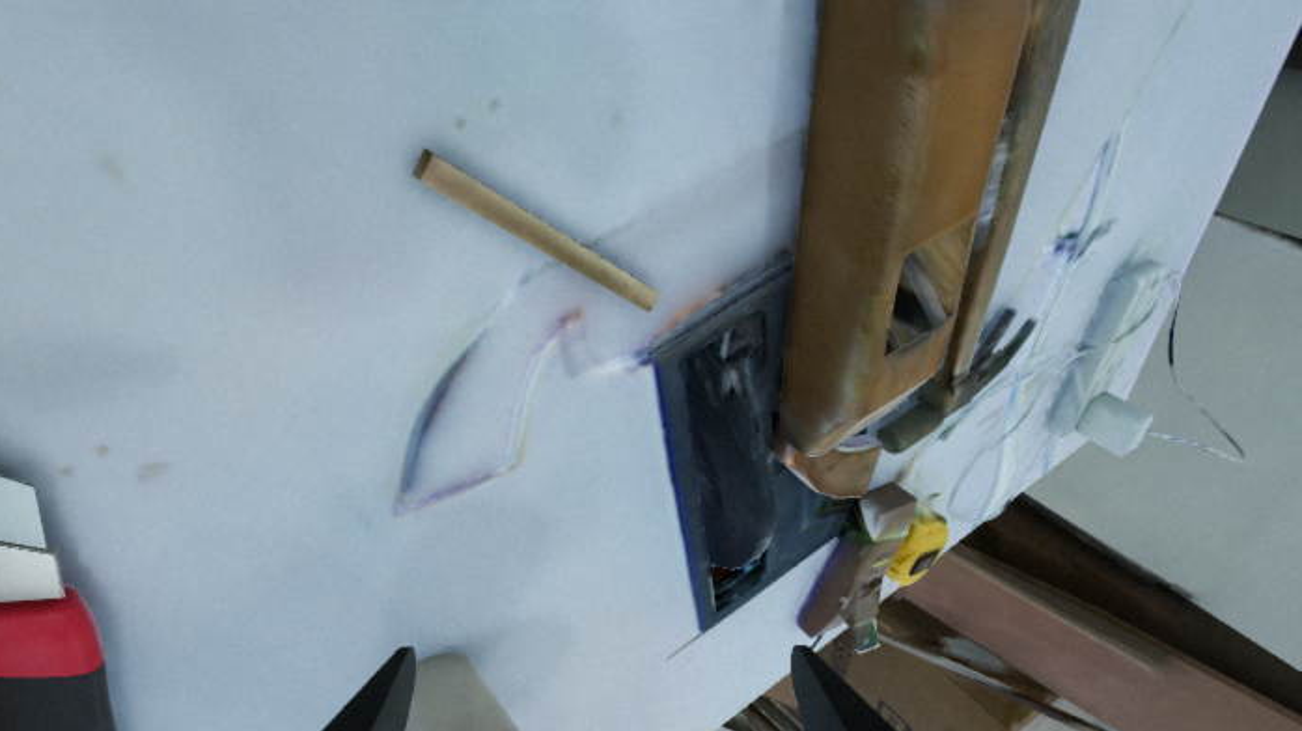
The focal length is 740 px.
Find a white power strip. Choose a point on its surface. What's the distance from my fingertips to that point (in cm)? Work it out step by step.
Where the fingertips would meet: at (603, 657), depth ~ 12.0 cm
White power strip: at (1146, 286), depth ~ 53.6 cm
Forward = object depth - fingertip depth = 53.6 - 12.0 = 41.6 cm
Right of the fingertips ~ 40.1 cm
Down from the fingertips ~ -15.0 cm
Straight-line distance = sqrt(forward**2 + right**2 + down**2) = sqrt(41.6**2 + 40.1**2 + (-15.0)**2) = 59.7 cm
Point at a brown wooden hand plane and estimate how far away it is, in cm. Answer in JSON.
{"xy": [920, 131], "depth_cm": 25.2}
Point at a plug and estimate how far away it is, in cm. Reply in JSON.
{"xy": [1101, 413], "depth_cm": 59.7}
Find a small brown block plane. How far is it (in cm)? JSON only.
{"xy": [881, 517], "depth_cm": 49.8}
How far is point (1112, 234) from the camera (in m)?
0.50
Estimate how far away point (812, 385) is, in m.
0.35
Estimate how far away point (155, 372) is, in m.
0.21
